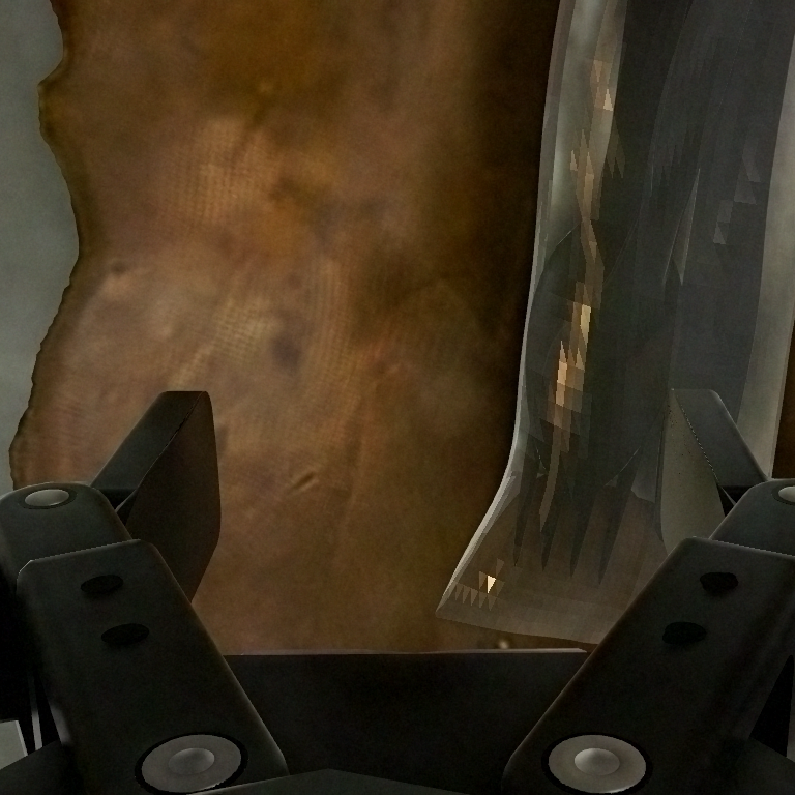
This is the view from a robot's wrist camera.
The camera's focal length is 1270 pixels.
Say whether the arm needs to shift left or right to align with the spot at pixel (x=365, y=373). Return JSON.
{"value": "left"}
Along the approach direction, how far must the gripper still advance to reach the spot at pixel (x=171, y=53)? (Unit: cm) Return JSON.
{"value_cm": 4.0}
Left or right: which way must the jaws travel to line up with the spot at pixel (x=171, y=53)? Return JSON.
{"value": "left"}
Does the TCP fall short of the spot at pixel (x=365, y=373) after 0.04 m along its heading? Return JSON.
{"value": true}
